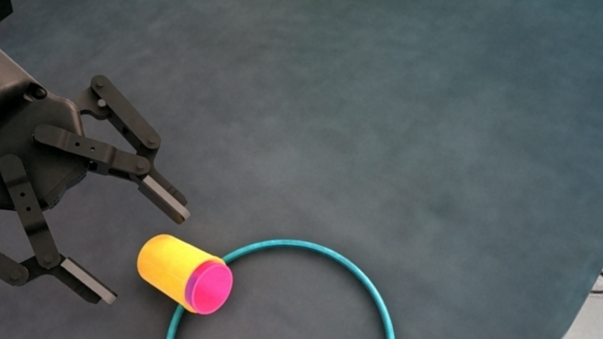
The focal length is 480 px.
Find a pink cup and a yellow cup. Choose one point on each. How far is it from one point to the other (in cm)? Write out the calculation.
Pink cup: at (198, 292), depth: about 31.7 cm
Yellow cup: at (170, 254), depth: about 30.3 cm
Offset in the image plane: about 3.1 cm
Depth offset = 31.7 - 30.3 = 1.4 cm
Total distance = sqrt(offset in the image plane^2 + depth offset^2) = sqrt(3.1^2 + 1.4^2) = 3.4 cm
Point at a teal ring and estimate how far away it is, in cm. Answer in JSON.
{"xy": [355, 269], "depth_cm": 31.6}
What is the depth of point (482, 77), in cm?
40.1
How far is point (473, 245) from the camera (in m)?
0.32
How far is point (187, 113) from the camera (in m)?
0.43
